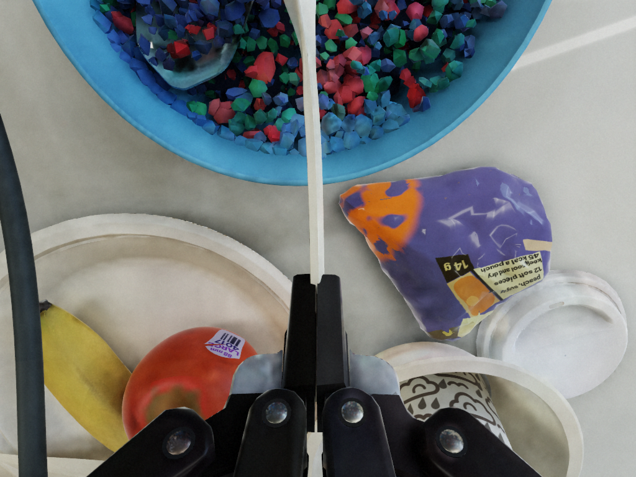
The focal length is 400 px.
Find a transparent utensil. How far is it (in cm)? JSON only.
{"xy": [221, 58], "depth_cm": 14.9}
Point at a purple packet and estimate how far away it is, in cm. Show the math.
Pixel: (472, 229)
Endpoints: (387, 275), (526, 181)
Size in pixels = √((526 − 387)² + (275 − 181)²) = 168 px
Real size ≈ 8.6 cm
Distance = focal length × real size / size in pixels = 400 × 8.6 / 168 = 20.5 cm
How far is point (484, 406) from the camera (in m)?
0.222
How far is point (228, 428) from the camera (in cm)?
8.3
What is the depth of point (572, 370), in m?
0.241
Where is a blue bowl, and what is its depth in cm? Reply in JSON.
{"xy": [79, 27], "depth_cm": 14.0}
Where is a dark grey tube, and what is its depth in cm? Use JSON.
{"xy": [33, 410], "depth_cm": 13.8}
